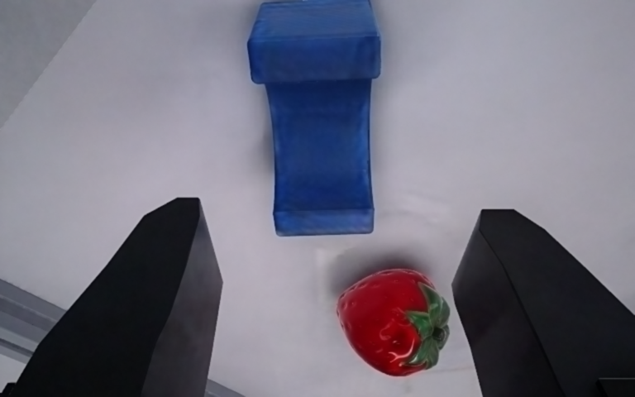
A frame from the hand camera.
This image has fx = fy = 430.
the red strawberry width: 4 cm
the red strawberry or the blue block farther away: the red strawberry
